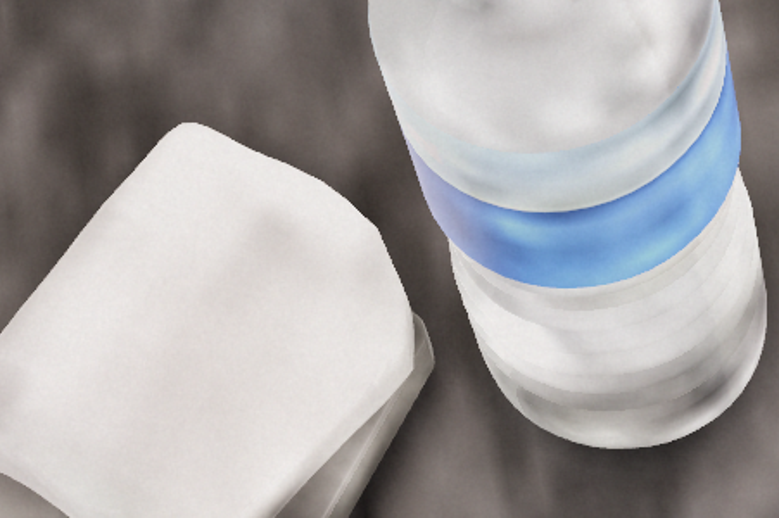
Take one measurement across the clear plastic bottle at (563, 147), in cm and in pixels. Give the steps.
Actual size ~ 6.2 cm
Edges: (418, 175), (737, 115)
Apparent size = sqrt((737 - 418)**2 + (175 - 115)**2) = 325 px
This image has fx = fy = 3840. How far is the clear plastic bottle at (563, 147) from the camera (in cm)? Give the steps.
Distance = focal length * actual size / apparent size = 3840 * 6.2 / 325 = 73.3 cm
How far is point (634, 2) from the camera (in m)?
0.669
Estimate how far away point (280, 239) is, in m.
0.820
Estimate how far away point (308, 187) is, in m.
0.824
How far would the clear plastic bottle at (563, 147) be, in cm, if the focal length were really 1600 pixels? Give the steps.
Distance = focal length * actual size / apparent size = 1600 * 6.2 / 325 = 30.5 cm
